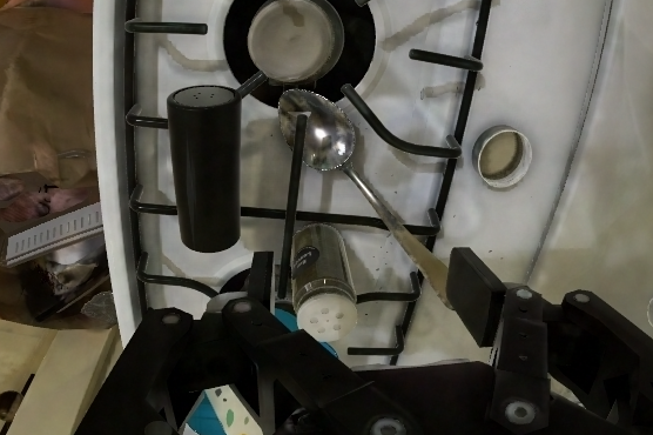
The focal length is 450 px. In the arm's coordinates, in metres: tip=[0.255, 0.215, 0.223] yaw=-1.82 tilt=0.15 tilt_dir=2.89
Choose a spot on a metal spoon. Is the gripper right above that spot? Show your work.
Metal spoon: pixel (321, 144)
Spot straight below the gripper: (324, 139)
Error right in the image ≈ -0.002 m
Error up in the image ≈ -0.004 m
Image right, in the arm's axes = (cos(yaw), sin(yaw)) = (cos(-1.82), sin(-1.82)) = (-0.247, -0.969)
Image up, in the arm's axes = (-sin(yaw), cos(yaw)) = (0.969, -0.247)
Move = error right × image right + error up × image up = -0.002 × (-0.247, -0.969) + (-0.004) × (0.969, -0.247) = (-0.003, 0.003) m
New position = tip + move = (0.255, 0.215) + (-0.003, 0.003) = (0.252, 0.218) m
Length of the move = √((-0.003)² + 0.003²) = 0.004 m
Lined up (within 0.02 m)? 0.004 < 0.02, so yes
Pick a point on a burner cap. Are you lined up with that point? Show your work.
Burner cap: pixel (276, 39)
Spot straight below the gripper: (324, 139)
Error right in the image ≈ -0.033 m
Error up in the image ≈ 0.069 m
Image right, in the arm's axes = (cos(yaw), sin(yaw)) = (cos(-1.82), sin(-1.82)) = (-0.247, -0.969)
Image up, in the arm's axes = (-sin(yaw), cos(yaw)) = (0.969, -0.247)
Move = error right × image right + error up × image up = -0.033 × (-0.247, -0.969) + 0.069 × (0.969, -0.247) = (0.075, 0.015) m
New position = tip + move = (0.255, 0.215) + (0.075, 0.015) = (0.330, 0.230) m
Length of the move = √(0.075² + 0.015²) = 0.076 m
Lined up (within 0.02 m)? 0.076 ≥ 0.02, so no
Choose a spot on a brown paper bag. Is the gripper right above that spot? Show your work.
Brown paper bag: pixel (19, 94)
Spot straight below the gripper: (324, 139)
Error right in the image ≈ -0.306 m
Error up in the image ≈ 0.020 m
Image right, in the arm's axes = (cos(yaw), sin(yaw)) = (cos(-1.82), sin(-1.82)) = (-0.247, -0.969)
Image up, in the arm's axes = (-sin(yaw), cos(yaw)) = (0.969, -0.247)
Move = error right × image right + error up × image up = -0.306 × (-0.247, -0.969) + 0.020 × (0.969, -0.247) = (0.095, 0.292) m
New position = tip + move = (0.255, 0.215) + (0.095, 0.292) = (0.350, 0.507) m
Length of the move = √(0.095² + 0.292²) = 0.307 m
Lined up (within 0.02 m)? 0.307 ≥ 0.02, so no
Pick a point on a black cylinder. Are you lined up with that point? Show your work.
Black cylinder: pixel (196, 160)
Spot straight below the gripper: (324, 139)
Error right in the image ≈ -0.074 m
Error up in the image ≈ 0.015 m (as if seen from straight overhead; perspective puts the point's pixel below the landing spot)
Image right, in the arm's axes = (cos(yaw), sin(yaw)) = (cos(-1.82), sin(-1.82)) = (-0.247, -0.969)
Image up, in the arm's axes = (-sin(yaw), cos(yaw)) = (0.969, -0.247)
Move = error right × image right + error up × image up = -0.074 × (-0.247, -0.969) + 0.015 × (0.969, -0.247) = (0.033, 0.068) m
New position = tip + move = (0.255, 0.215) + (0.033, 0.068) = (0.288, 0.283) m
Length of the move = √(0.033² + 0.068²) = 0.076 m
Lined up (within 0.02 m)? 0.076 ≥ 0.02, so no
